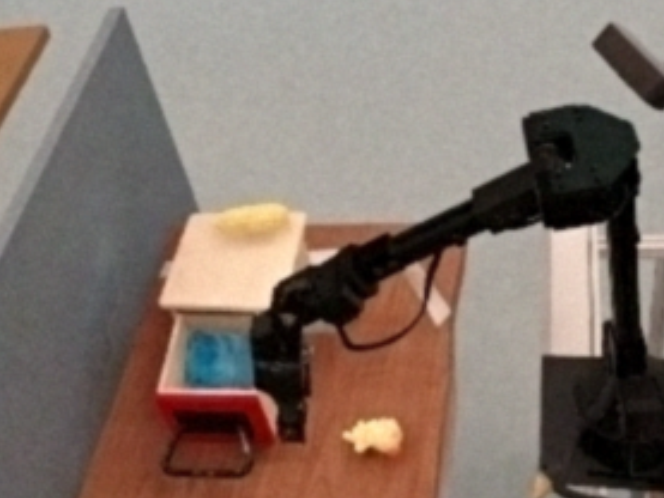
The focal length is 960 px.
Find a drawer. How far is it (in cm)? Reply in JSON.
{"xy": [243, 415], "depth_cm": 103.0}
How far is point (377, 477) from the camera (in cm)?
100.9
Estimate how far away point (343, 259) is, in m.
0.78
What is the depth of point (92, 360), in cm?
112.4
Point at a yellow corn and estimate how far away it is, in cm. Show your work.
Location: (240, 223)
Edges: (213, 223), (289, 215)
Apparent span = √((289 - 213)² + (223 - 215)²) = 76 px
Actual span ≈ 9.3 cm
Depth = focal length · actual span / apparent span = 960 · 9.3 / 76 = 117.5 cm
